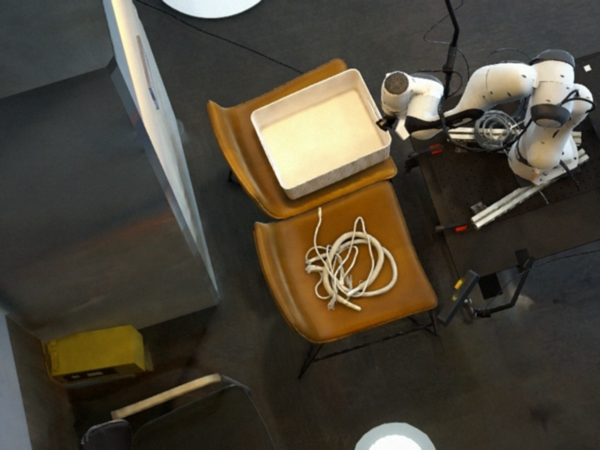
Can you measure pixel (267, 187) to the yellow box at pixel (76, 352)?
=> 0.96 meters.
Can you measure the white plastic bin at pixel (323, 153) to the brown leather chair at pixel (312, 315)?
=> 0.54 meters.
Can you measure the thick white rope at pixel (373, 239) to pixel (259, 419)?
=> 0.73 meters.
